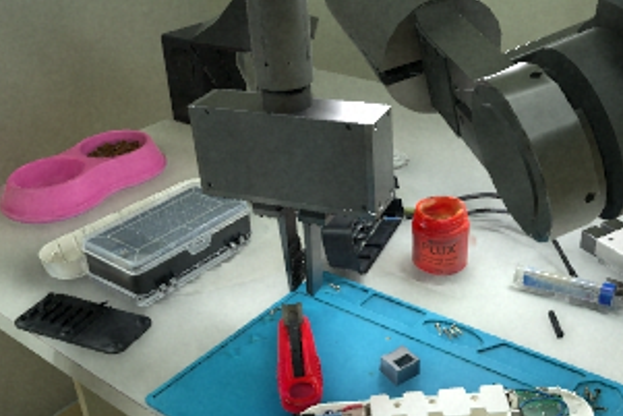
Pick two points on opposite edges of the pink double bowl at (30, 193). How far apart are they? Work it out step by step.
Physical size ~ 20.5 cm
Opposite edges: (2, 211), (157, 145)
Apparent size = sqrt((157 - 2)**2 + (211 - 145)**2) = 168 px
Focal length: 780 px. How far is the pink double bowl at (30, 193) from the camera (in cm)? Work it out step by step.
Depth = focal length * physical size / apparent size = 780 * 20.5 / 168 = 95.2 cm
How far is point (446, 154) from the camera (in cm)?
103.4
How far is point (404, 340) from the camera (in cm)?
68.4
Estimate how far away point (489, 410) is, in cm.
55.7
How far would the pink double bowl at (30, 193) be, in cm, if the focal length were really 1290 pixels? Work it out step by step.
Depth = focal length * physical size / apparent size = 1290 * 20.5 / 168 = 157.4 cm
